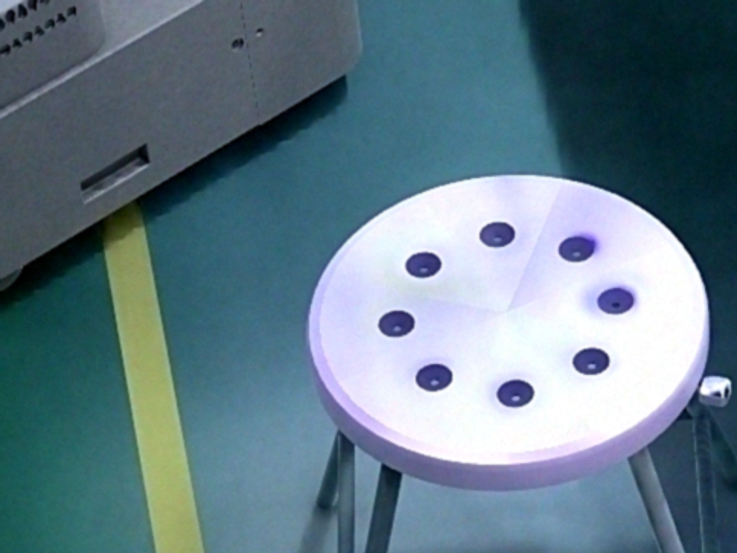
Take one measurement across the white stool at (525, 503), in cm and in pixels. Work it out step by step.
Physical size ≈ 31.9 cm
Endpoints: (338, 514), (715, 492)
Size in the image = sqrt((715 - 338)^2 + (514 - 492)^2) = 378 px
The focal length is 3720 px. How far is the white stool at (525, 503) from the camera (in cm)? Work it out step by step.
Distance = focal length * physical size / size in the image = 3720 * 31.9 / 378 = 313.9 cm
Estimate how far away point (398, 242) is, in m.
2.940
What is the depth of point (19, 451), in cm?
338.7
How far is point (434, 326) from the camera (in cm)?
287.8
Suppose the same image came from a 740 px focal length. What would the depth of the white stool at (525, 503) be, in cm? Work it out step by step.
Distance = focal length * physical size / size in the image = 740 * 31.9 / 378 = 62.4 cm
